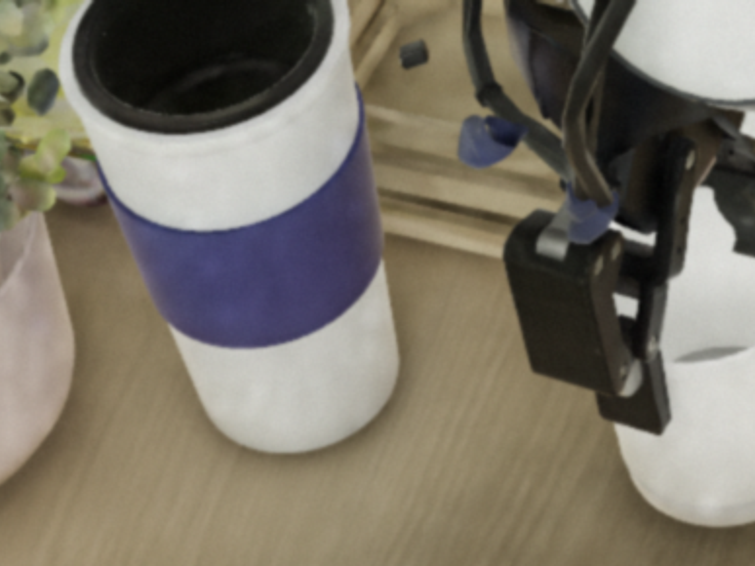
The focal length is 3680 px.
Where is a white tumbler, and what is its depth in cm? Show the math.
Position in the image: (188, 104)
Edge pixels: (125, 237), (378, 196)
Size in the image = sqrt((378 - 125)^2 + (237 - 196)^2) = 256 px
Real size ≈ 8.1 cm
Distance = focal length * real size / size in the image = 3680 * 8.1 / 256 = 116.4 cm
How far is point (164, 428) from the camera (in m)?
1.230
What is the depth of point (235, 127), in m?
1.088
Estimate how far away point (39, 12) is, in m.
1.159
